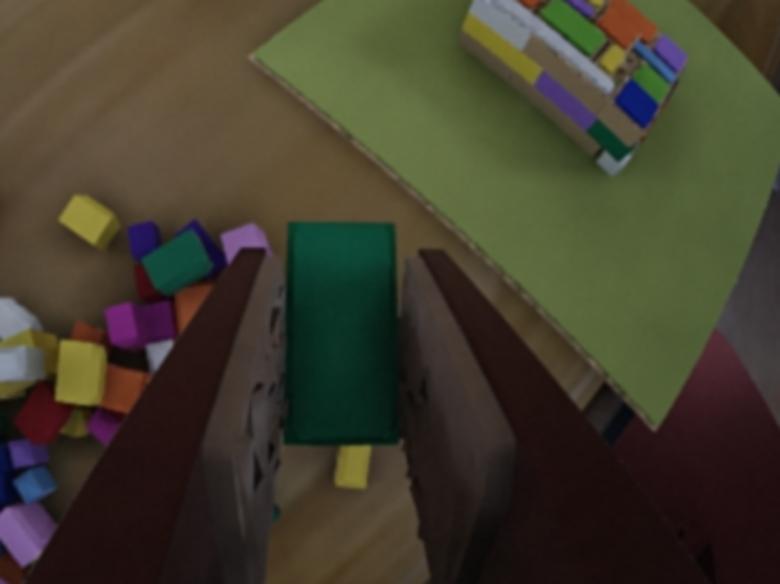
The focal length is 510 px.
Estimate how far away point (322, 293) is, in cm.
6.9
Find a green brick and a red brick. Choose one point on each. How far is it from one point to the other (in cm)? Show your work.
Green brick: at (182, 271), depth ≈ 13.0 cm
Red brick: at (35, 425), depth ≈ 12.3 cm
Gap in the image plane ≈ 6.2 cm
Depth gap = 13.0 - 12.3 = 0.7 cm
Distance = sqrt(gap in the image plane^2 + depth gap^2) = sqrt(6.2^2 + 0.7^2) = 6.2 cm
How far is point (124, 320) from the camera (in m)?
0.130
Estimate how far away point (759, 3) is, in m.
0.197
